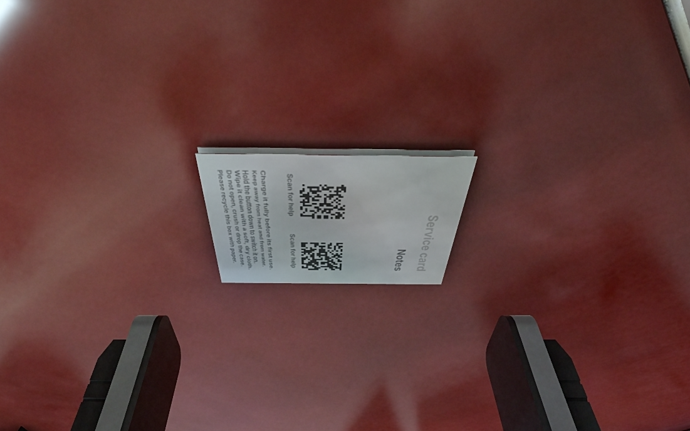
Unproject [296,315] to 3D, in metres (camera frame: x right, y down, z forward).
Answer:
(-0.018, 0.036, 0.174)

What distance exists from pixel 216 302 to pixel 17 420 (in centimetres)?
14.5

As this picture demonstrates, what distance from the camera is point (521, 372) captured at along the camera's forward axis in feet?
0.354

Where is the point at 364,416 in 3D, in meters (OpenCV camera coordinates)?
(0.009, 0.096, 0.232)

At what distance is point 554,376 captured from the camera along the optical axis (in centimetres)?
10.6

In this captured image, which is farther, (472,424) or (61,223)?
(472,424)

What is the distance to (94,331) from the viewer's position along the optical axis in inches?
6.99

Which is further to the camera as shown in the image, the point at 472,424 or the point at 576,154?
the point at 472,424

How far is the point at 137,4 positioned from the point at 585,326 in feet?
0.590

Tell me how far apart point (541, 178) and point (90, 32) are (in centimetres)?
11.7

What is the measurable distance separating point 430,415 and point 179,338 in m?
0.126

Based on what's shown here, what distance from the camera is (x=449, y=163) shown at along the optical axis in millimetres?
123

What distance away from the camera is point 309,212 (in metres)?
0.133

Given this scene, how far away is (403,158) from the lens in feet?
0.400

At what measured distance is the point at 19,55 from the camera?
0.343 ft

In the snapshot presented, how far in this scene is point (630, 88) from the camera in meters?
0.116

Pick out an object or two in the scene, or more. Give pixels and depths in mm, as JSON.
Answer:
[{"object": "small white card", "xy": [385, 242], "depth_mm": 143}]
